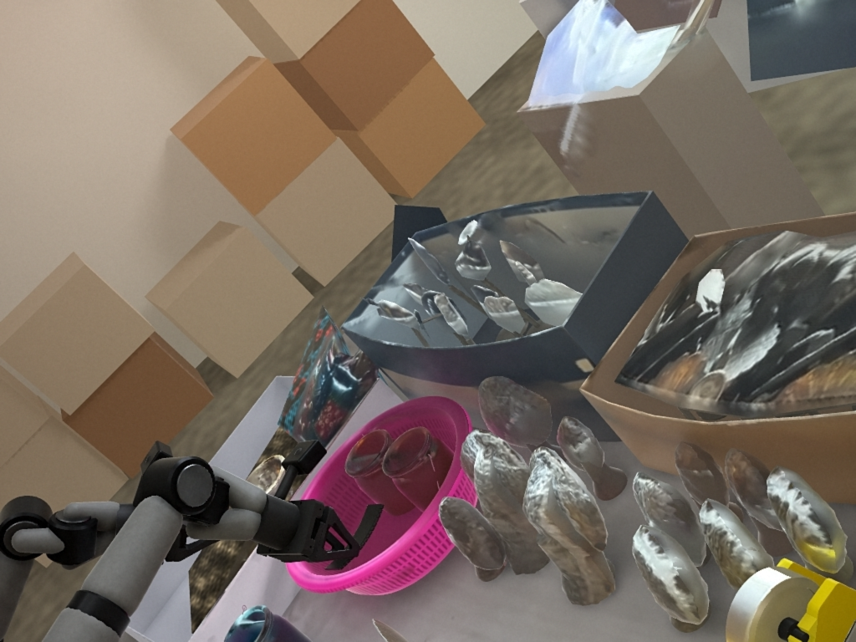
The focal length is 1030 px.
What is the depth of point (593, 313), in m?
1.13
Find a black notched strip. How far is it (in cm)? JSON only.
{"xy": [366, 527], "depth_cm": 130.9}
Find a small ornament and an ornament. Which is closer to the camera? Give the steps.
Small ornament: pixel (825, 545), depth ≈ 82.5 cm
Ornament: pixel (581, 528), depth ≈ 103.8 cm
Comparison: 82.5 < 103.8
Closer to the camera: small ornament
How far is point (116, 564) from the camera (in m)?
1.06
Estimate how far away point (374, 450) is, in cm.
143.0
